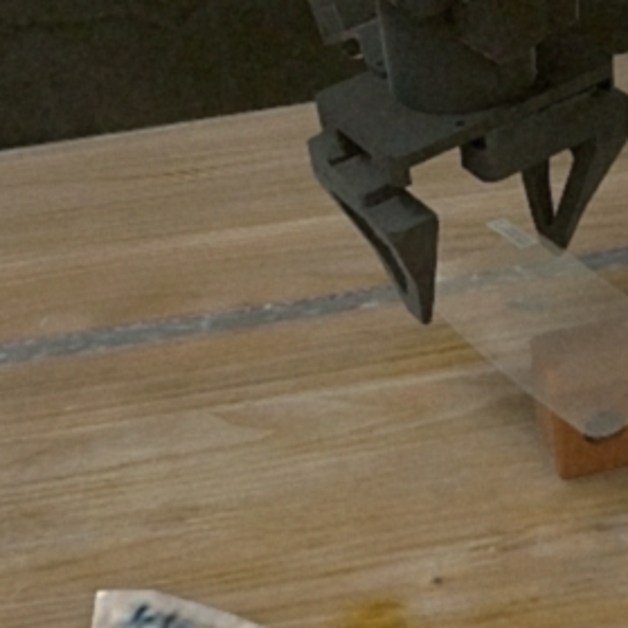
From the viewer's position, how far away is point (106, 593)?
518 mm

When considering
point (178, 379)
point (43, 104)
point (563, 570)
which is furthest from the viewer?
point (43, 104)

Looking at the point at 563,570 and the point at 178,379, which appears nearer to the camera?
the point at 563,570

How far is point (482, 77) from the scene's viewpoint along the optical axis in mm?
436

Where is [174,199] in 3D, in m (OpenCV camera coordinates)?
(-0.092, -0.076, 0.813)

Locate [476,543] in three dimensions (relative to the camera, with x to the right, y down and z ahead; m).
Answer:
(0.070, 0.099, 0.514)

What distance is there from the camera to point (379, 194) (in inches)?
18.08

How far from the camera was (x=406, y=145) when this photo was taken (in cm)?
43.5

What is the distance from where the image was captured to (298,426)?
0.600m

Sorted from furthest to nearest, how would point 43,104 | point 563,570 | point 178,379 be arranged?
point 43,104, point 178,379, point 563,570

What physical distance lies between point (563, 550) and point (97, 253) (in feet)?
1.275

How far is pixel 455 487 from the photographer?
0.544 meters

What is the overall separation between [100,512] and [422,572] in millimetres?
163

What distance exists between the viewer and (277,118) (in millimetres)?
885

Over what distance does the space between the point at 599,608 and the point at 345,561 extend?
0.112 m

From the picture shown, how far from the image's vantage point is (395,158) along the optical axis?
0.431m

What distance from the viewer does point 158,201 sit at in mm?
814

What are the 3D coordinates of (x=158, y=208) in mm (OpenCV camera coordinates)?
(-102, -69, 807)

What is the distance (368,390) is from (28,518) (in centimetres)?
17.5

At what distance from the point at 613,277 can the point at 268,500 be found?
0.759 feet

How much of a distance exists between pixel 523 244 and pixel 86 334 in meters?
0.283

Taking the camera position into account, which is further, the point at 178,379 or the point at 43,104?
the point at 43,104
